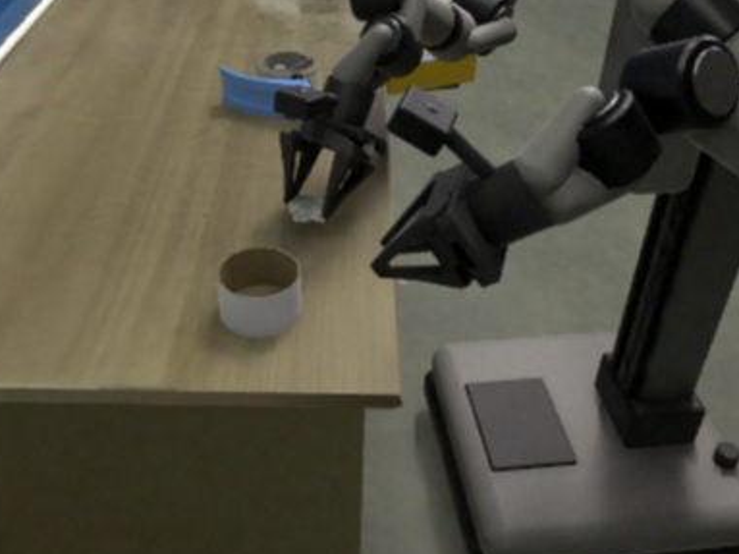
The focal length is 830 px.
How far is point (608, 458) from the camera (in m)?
1.411
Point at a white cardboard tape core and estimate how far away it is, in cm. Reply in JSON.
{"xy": [282, 271], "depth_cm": 83.1}
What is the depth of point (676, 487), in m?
1.364
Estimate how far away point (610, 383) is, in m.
1.467
